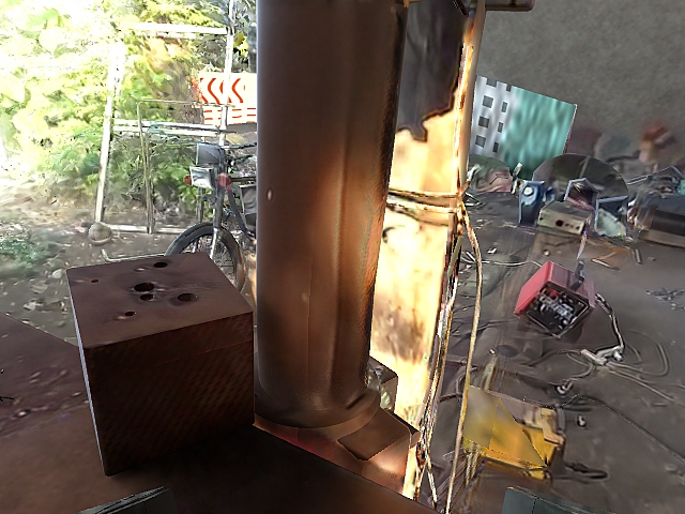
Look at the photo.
1. Tell me the distance from the camera to the point at (347, 486). Answer in inches. No need to be exact.
8 inches
2. what depth is the brown block at (154, 316) at
Answer in inches. No need to be exact.
8 inches
3. Can you measure the point at (161, 307) to the point at (146, 367), in inches? No need to be exact.
1 inch
4. Distance of the point at (186, 334) from the lens, in inches? No need to be exact.
7 inches
5. depth from camera for the point at (157, 348)
Answer in inches. No need to be exact.
7 inches
6. From the viewpoint of this shot, is the point at (146, 367) under 20 inches away?
Yep
7. how far is it the point at (12, 422) to the point at (186, 334)
Answer in inches. No need to be exact.
4 inches
8. Length of the straight line joining the point at (347, 486) and the point at (148, 407), in inches? No need to be exact.
3 inches
